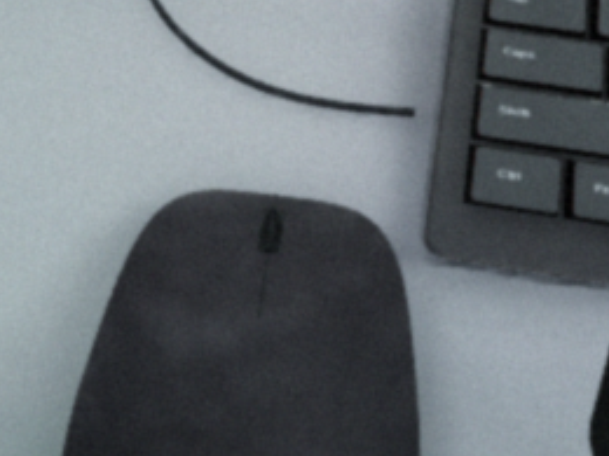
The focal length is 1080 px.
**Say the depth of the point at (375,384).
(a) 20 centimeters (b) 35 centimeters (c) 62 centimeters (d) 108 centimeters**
a

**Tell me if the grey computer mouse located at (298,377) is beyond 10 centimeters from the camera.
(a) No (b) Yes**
b

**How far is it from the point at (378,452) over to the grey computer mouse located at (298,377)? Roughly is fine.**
2 centimeters

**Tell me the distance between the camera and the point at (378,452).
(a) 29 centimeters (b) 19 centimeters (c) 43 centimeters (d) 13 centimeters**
b

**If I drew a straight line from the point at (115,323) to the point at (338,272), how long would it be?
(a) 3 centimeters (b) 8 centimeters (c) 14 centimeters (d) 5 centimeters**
d

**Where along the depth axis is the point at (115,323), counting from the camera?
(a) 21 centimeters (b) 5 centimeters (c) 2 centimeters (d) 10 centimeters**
a

